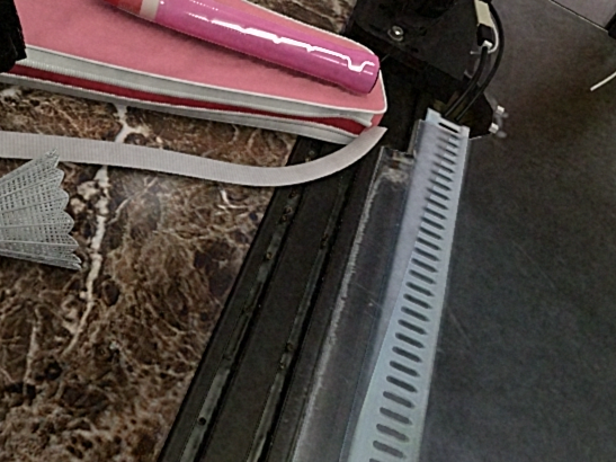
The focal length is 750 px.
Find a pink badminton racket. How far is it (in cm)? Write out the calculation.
Pixel: (333, 64)
Endpoints: (236, 50), (249, 13)
Span in the image = sqrt((249 - 236)^2 + (50 - 13)^2) = 39 px
Physical span ≈ 2.5 cm
Depth = focal length * physical span / span in the image = 750 * 2.5 / 39 = 48.1 cm
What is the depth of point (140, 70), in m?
0.464
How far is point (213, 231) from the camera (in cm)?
44.9
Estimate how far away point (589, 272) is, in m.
0.563
